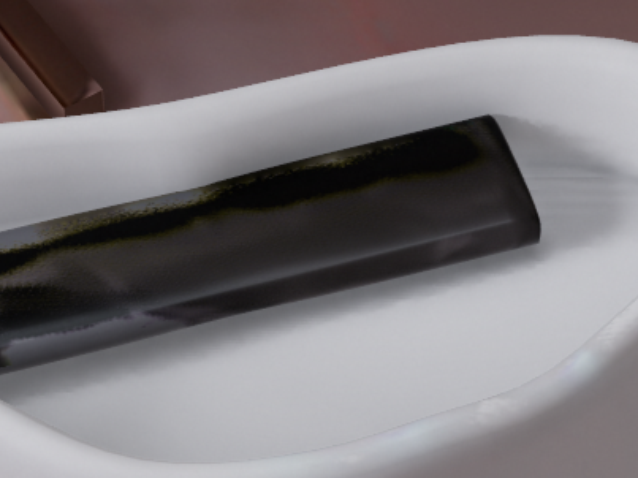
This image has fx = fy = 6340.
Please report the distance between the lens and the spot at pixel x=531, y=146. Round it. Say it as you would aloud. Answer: eleven feet
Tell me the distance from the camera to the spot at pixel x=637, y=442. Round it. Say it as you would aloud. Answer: ten feet
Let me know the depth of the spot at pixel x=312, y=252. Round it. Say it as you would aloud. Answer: ten feet
